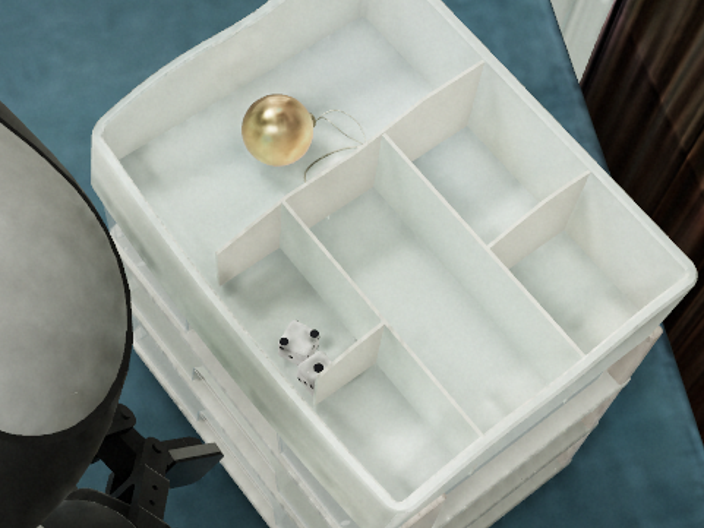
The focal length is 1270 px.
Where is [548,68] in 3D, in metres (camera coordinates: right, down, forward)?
(0.128, -0.128, 0.837)

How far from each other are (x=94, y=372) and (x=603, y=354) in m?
0.268

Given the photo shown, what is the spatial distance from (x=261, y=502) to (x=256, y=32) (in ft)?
0.862

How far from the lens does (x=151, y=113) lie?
1.818 ft

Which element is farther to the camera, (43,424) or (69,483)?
(69,483)

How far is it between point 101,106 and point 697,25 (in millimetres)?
444

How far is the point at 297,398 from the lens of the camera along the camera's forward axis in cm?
49.2

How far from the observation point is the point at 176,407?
71.6cm

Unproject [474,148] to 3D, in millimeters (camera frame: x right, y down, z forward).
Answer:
(56, -53, 582)

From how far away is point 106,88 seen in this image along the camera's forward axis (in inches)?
31.84

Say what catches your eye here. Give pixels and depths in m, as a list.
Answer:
- white drawer cabinet [521,246]: 0.540 m
- die [300,344]: 0.517 m

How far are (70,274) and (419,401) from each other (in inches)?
10.51

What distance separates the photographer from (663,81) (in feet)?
3.337

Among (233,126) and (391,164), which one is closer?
(391,164)

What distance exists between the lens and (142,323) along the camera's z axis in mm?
663

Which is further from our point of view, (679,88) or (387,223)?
(679,88)

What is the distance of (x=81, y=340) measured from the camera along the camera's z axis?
264 millimetres

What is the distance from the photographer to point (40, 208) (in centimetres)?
26.5
